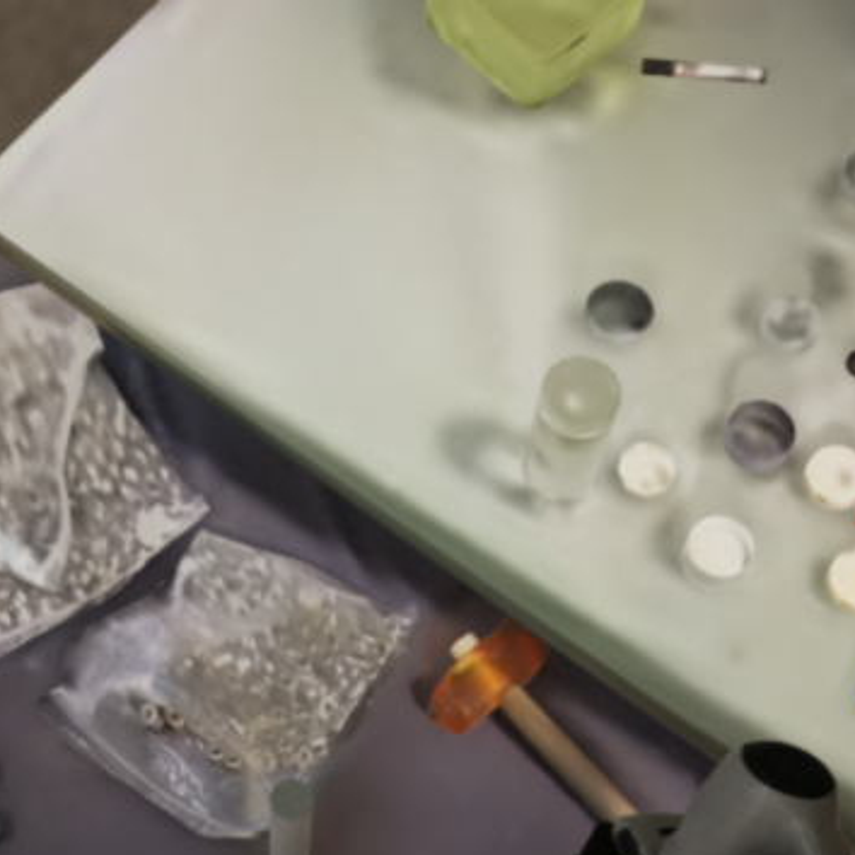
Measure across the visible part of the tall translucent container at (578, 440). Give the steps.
Actual span ≈ 6.7 cm
Edge pixels: (534, 415), (606, 439)
Span in the image = sqrt((606 - 534)^2 + (439 - 415)^2) = 76 px
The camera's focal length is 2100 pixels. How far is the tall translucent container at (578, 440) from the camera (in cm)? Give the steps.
Depth = focal length * actual span / span in the image = 2100 * 6.7 / 76 = 185.1 cm
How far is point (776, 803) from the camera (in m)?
1.476
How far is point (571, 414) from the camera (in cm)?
180.7
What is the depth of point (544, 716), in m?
2.016
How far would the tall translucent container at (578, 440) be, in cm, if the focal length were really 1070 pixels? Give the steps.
Depth = focal length * actual span / span in the image = 1070 * 6.7 / 76 = 94.3 cm
